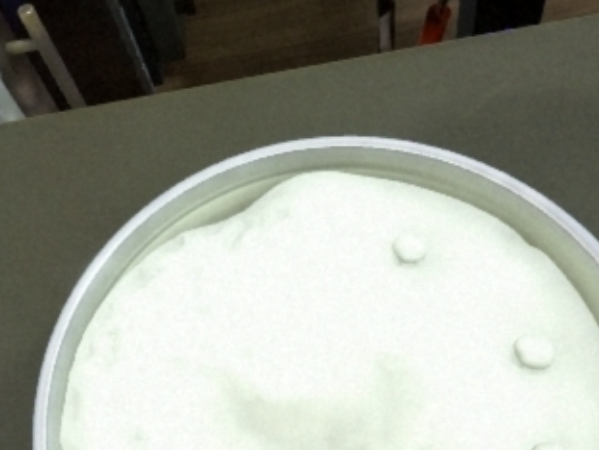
larger camera distance point <77, 177> or point <569, 258> - Point <77, 177>.
distance the white powder at <331, 381> to the white bowl at <469, 177> - 73 mm.
est. distance point <285, 122> to point <89, 368> - 161 mm.
the white bowl at <469, 177> or point <423, 41> nearer camera - The white bowl at <469, 177>.
the white powder at <331, 381> or point <285, 122> farther away - Point <285, 122>.
estimated depth of point <310, 116> - 332 mm.
